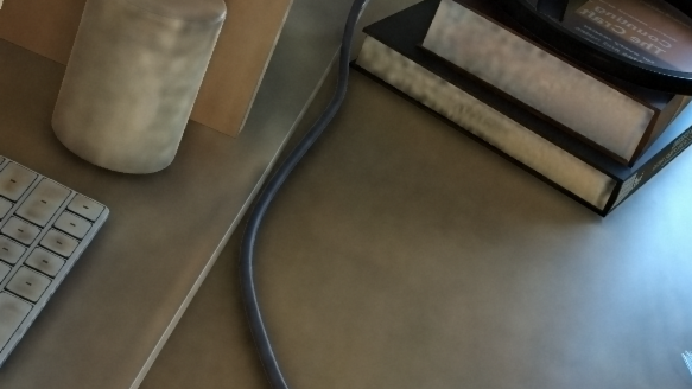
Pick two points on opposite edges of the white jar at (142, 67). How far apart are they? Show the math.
Physical span ~ 6.4 cm
Opposite edges: (73, 44), (199, 86)
Apparent span = sqrt((199 - 73)**2 + (86 - 44)**2) = 133 px
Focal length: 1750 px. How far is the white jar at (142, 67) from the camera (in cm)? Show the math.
Depth = focal length * physical span / apparent span = 1750 * 6.4 / 133 = 84.2 cm
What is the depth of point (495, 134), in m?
1.101
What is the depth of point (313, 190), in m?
0.974
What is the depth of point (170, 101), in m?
0.858
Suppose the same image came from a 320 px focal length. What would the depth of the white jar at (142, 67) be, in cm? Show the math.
Depth = focal length * physical span / apparent span = 320 * 6.4 / 133 = 15.4 cm
